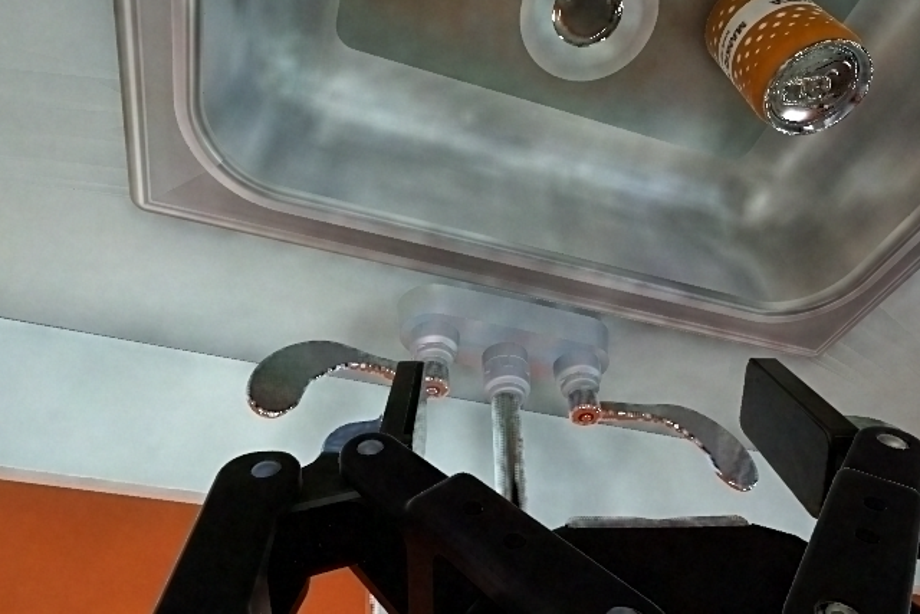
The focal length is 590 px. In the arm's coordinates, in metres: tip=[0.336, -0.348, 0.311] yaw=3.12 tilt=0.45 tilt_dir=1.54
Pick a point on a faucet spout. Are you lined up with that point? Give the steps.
Faucet spout: pixel (503, 470)
Spot straight below the gripper: (511, 16)
Gap right in the picture ≈ -0.010 m
Gap up in the picture ≈ -0.171 m
Picture right, in the arm's axes = (cos(yaw), sin(yaw)) = (cos(3.12), sin(3.12)) = (-1.000, 0.022)
Picture up, in the arm's axes = (-sin(yaw), cos(yaw)) = (-0.022, -1.000)
Move = gap right · picture right + gap up · picture up = -0.010 · (-1.000, 0.022) + (-0.171) · (-0.022, -1.000) = (0.014, 0.171) m
Goal = tip + move = (0.336, -0.348) + (0.014, 0.171) = (0.350, -0.177) m
Distance to move = √(0.014² + 0.171²) = 0.172 m
Lined up (within 0.02 m)? 0.172 ≥ 0.02, so no
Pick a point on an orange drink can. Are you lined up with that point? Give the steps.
Orange drink can: pixel (775, 48)
Spot straight below the gripper: (511, 16)
Gap right in the picture ≈ 0.131 m
Gap up in the picture ≈ 0.014 m, after correcting for the viewing angle (in raw pixels, the point is below the landing spot)
Picture right, in the arm's axes = (cos(yaw), sin(yaw)) = (cos(3.12), sin(3.12)) = (-1.000, 0.022)
Picture up, in the arm's axes = (-sin(yaw), cos(yaw)) = (-0.022, -1.000)
Move = gap right · picture right + gap up · picture up = 0.131 · (-1.000, 0.022) + 0.014 · (-0.022, -1.000) = (-0.131, -0.011) m
Goal = tip + move = (0.336, -0.348) + (-0.131, -0.011) = (0.205, -0.359) m
Distance to move = √((-0.131)² + (-0.011)²) = 0.131 m
Lined up (within 0.02 m)? 0.131 ≥ 0.02, so no
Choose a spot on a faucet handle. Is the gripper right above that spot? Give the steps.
Faucet handle: pixel (289, 377)
Spot straight below the gripper: (511, 16)
Gap right in the picture ≈ -0.125 m
Gap up in the picture ≈ -0.116 m
Picture right, in the arm's axes = (cos(yaw), sin(yaw)) = (cos(3.12), sin(3.12)) = (-1.000, 0.022)
Picture up, in the arm's axes = (-sin(yaw), cos(yaw)) = (-0.022, -1.000)
Move = gap right · picture right + gap up · picture up = -0.125 · (-1.000, 0.022) + (-0.116) · (-0.022, -1.000) = (0.128, 0.113) m
Goal = tip + move = (0.336, -0.348) + (0.128, 0.113) = (0.464, -0.235) m
Distance to move = √(0.128² + 0.113²) = 0.171 m
Lined up (within 0.02 m)? 0.171 ≥ 0.02, so no
